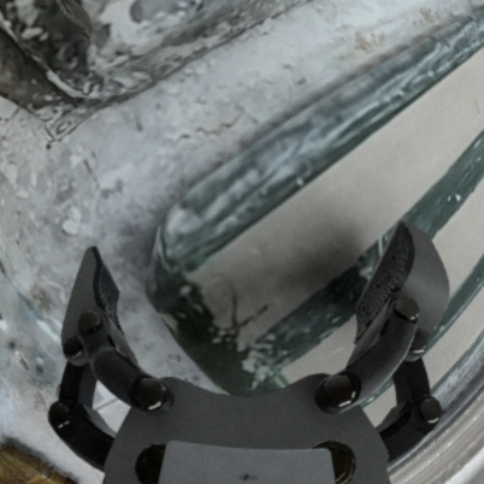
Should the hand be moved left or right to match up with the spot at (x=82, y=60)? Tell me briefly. Left, as far as I can tell.
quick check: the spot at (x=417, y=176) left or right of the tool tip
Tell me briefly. Right, I think.
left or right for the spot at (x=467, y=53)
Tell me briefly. It's right for the spot at (x=467, y=53).
